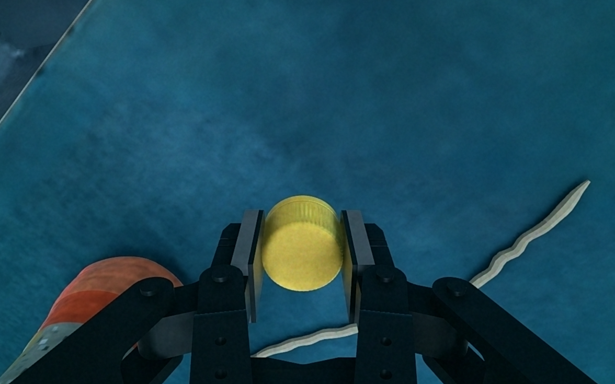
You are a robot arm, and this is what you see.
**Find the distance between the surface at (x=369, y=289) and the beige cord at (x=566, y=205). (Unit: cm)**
12.9 cm

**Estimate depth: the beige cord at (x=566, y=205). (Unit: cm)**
20.5 cm

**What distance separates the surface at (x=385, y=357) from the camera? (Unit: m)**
0.095 m

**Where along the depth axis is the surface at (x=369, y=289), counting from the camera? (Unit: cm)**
12.3 cm

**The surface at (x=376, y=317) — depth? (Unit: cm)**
10.6 cm

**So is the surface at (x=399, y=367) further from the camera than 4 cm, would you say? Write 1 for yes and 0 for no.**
1

